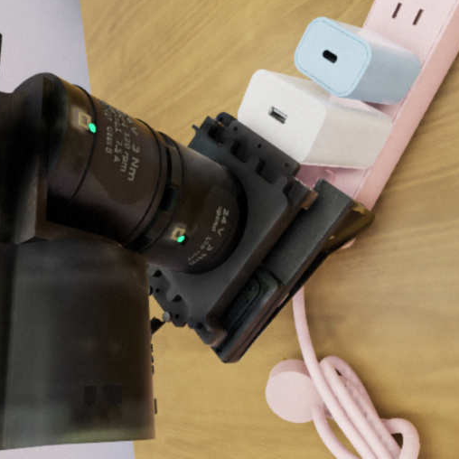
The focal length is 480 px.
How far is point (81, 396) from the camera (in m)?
0.126
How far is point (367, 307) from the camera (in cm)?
29.7
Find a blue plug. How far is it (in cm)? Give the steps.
Location: (379, 69)
Edges: (301, 37), (408, 90)
Size in the image = sqrt((408 - 301)^2 + (90 - 37)^2) = 119 px
Real size ≈ 5.9 cm
Distance = focal length * real size / size in the image = 480 * 5.9 / 119 = 23.8 cm
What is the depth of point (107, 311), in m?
0.140
